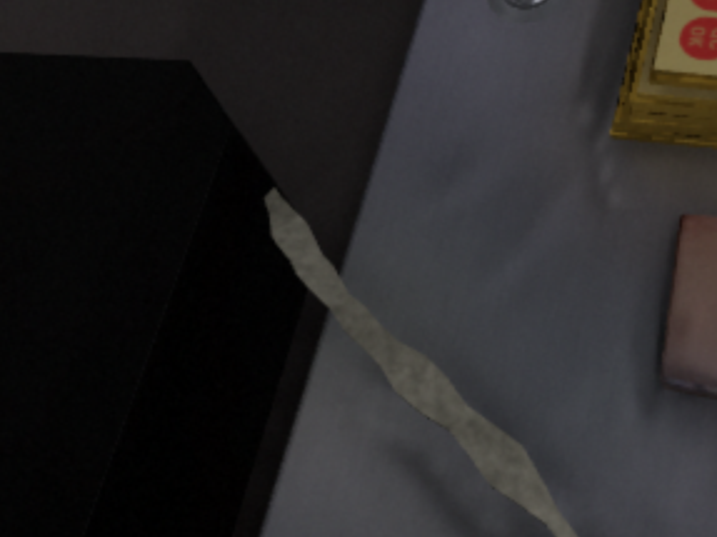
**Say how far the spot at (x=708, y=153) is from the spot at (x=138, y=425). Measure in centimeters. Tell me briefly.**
~71 cm

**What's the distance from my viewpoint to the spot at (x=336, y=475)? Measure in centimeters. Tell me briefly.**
Close to 28 cm.

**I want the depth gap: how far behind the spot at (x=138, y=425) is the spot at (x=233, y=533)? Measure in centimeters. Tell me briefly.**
Roughly 19 cm.

